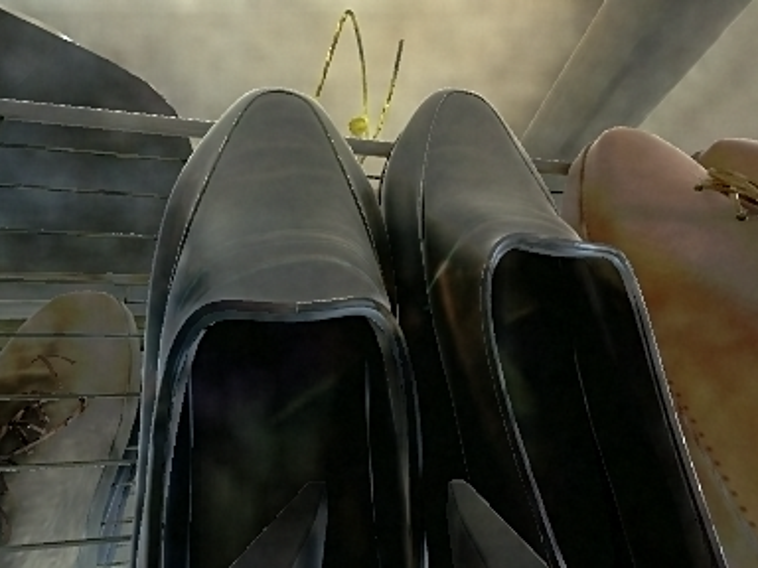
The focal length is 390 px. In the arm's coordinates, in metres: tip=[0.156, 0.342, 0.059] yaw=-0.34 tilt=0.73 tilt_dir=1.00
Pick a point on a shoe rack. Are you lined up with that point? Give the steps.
Shoe rack: pixel (32, 111)
Where the gripper would land if lowered straight down: (354, 501)
Error right in the image ≈ -0.195 m
Error up in the image ≈ 0.201 m
Image right, in the arm's axes = (cos(yaw), sin(yaw)) = (cos(-0.34), sin(-0.34)) = (0.943, -0.333)
Image up, in the arm's axes = (-sin(yaw), cos(yaw)) = (0.333, 0.943)
Move = error right × image right + error up × image up = -0.195 × (0.943, -0.333) + 0.201 × (0.333, 0.943) = (-0.117, 0.254) m
Goal = tip + move = (0.156, 0.342) + (-0.117, 0.254) = (0.039, 0.596) m
Distance to move = √((-0.117)² + 0.254²) = 0.280 m
Lined up (within 0.02 m)? 0.280 ≥ 0.02, so no
